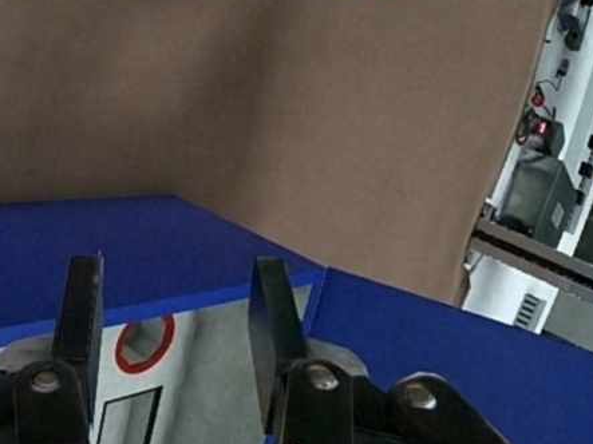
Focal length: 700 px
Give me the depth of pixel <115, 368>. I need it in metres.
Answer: Roughly 0.373 m from the viewpoint.
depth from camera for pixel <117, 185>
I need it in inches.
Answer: Looks like 15.5 in.
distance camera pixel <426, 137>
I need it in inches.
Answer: About 27.0 in.
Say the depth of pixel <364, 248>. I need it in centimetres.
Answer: I'd say 66.2 cm.
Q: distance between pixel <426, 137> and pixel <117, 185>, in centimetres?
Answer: Straight line: 37.9 cm.
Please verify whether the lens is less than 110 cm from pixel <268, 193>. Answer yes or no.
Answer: yes
